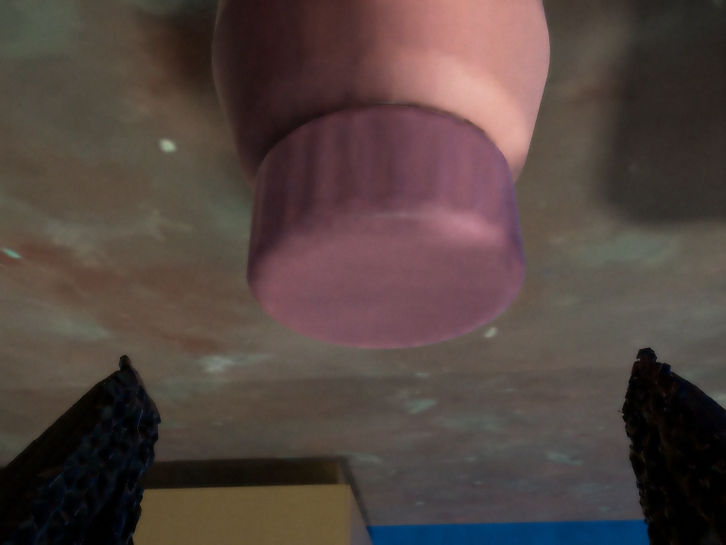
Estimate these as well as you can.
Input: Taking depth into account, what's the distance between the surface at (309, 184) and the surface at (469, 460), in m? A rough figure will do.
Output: roughly 0.88m
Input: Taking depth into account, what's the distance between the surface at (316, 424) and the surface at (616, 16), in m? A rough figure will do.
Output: roughly 0.60m
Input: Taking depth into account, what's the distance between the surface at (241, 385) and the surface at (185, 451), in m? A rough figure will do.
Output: roughly 0.25m
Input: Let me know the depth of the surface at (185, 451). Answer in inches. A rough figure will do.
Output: roughly 36in
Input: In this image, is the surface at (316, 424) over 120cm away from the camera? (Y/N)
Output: N
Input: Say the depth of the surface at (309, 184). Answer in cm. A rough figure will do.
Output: roughly 12cm
